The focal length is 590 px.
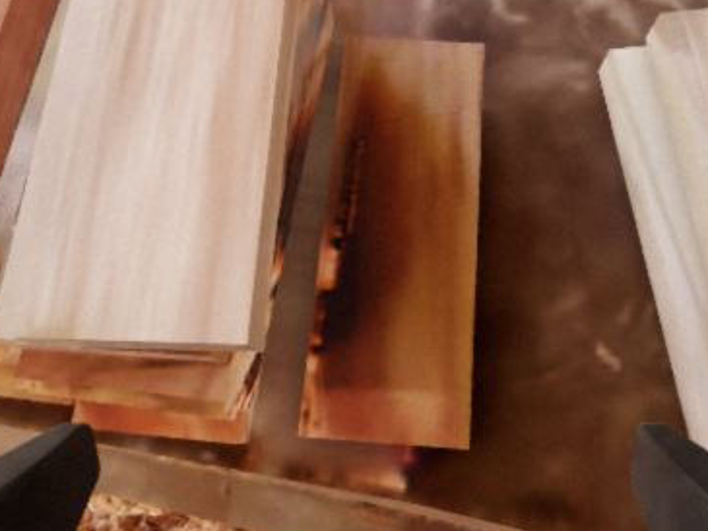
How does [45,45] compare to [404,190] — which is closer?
[45,45]

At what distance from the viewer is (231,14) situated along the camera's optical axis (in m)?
0.195

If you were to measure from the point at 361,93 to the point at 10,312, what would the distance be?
0.183 meters

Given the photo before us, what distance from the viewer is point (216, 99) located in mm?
187

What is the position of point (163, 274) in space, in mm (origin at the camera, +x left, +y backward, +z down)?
(54, -174, 2)

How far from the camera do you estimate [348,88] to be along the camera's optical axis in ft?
0.965

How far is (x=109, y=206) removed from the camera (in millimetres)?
181

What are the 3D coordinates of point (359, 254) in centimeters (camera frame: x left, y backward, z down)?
(-0.4, -27.2, -0.5)

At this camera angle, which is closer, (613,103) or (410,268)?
(410,268)

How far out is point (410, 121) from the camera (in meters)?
0.286

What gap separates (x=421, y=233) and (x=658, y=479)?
0.637 feet

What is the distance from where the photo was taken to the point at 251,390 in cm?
25.5

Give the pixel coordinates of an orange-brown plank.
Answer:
(400,330)

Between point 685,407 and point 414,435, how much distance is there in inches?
4.85

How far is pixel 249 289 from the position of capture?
0.170 metres

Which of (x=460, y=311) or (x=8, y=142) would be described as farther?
(x=460, y=311)

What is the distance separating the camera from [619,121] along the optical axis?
0.932 feet

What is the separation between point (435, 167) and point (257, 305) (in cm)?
13.7
